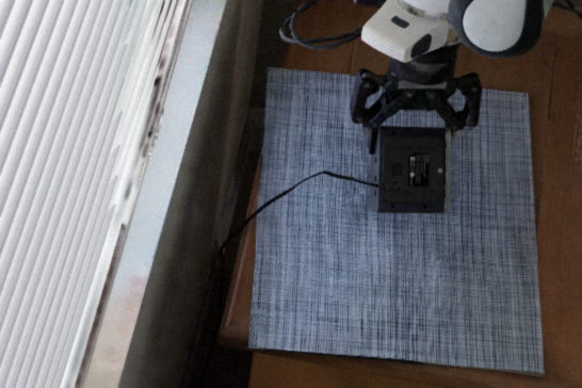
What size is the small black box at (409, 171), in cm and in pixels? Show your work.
Actual size ≈ 9.8 cm
Edges: (409, 213), (411, 127)
Size in pixels = √((411 - 409)² + (213 - 127)²) = 86 px
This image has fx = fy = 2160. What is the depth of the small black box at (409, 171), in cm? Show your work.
Distance = focal length · actual size / size in pixels = 2160 · 9.8 / 86 = 246.1 cm
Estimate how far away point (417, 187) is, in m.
2.451
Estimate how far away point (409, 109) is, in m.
2.444
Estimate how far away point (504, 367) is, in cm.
240.4
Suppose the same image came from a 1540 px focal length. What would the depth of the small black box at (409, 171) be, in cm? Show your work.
Distance = focal length · actual size / size in pixels = 1540 · 9.8 / 86 = 175.5 cm
